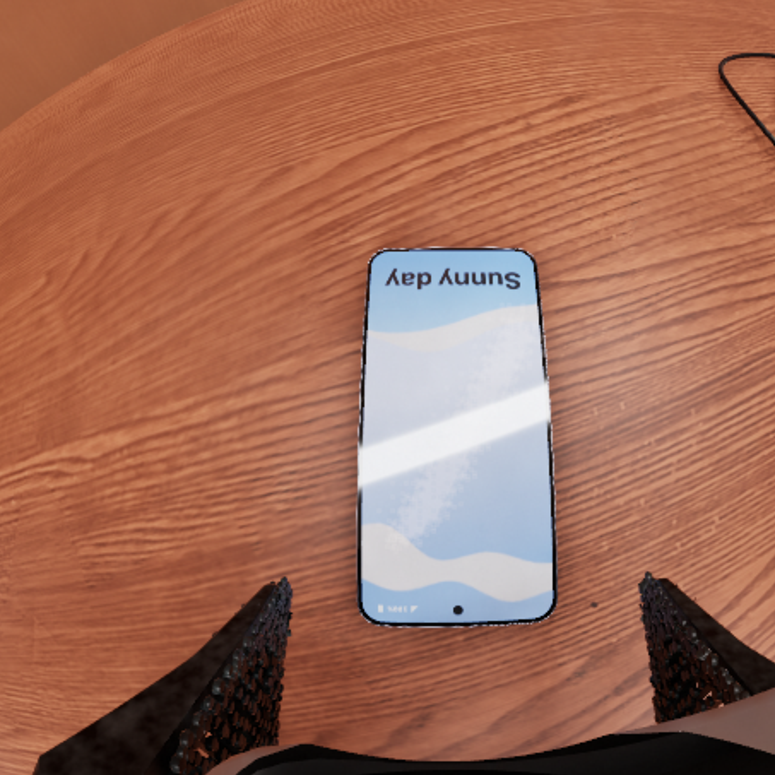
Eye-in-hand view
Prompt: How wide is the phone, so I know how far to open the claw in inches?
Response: 3.0 in

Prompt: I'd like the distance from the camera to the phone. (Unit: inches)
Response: 7.4 in

